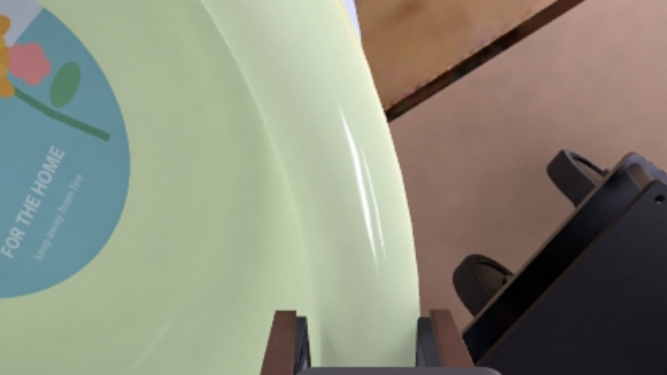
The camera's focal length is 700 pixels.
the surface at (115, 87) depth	26.0 cm
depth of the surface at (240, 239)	26.8 cm
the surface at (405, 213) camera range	13.6 cm
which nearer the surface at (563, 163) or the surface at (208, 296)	The surface at (208, 296)
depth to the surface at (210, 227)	27.8 cm
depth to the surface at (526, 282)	102.6 cm
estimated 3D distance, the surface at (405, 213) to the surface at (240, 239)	14.2 cm
